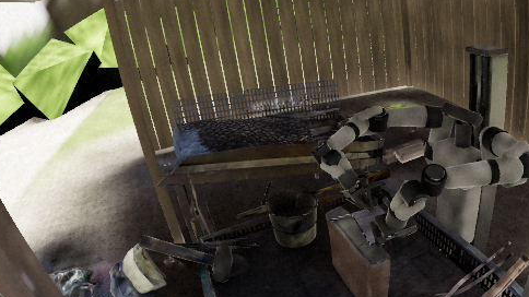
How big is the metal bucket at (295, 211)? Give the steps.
Physical size ≈ 24.2 cm
Edges: (291, 189), (291, 247)
Size in the image = 247 - 189 = 58 px
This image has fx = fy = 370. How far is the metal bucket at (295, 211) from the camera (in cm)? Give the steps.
Depth = focal length × physical size / size in the image = 370 × 24.2 / 58 = 154.4 cm
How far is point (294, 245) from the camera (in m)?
1.446
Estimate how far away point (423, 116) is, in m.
1.276
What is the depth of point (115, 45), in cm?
177.1
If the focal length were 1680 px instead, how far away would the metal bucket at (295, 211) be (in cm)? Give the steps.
Depth = focal length × physical size / size in the image = 1680 × 24.2 / 58 = 701.0 cm
